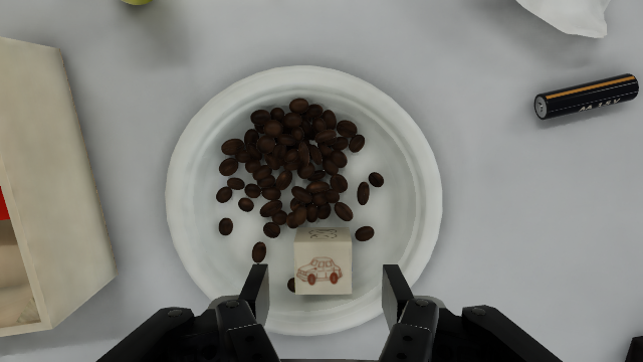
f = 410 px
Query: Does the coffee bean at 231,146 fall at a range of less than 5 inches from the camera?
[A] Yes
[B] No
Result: B
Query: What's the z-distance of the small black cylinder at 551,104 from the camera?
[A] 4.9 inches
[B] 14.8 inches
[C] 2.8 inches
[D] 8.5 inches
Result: D
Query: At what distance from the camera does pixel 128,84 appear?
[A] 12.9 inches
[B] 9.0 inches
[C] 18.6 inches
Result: B
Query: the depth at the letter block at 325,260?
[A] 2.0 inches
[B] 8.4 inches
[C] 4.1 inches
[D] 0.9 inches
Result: B
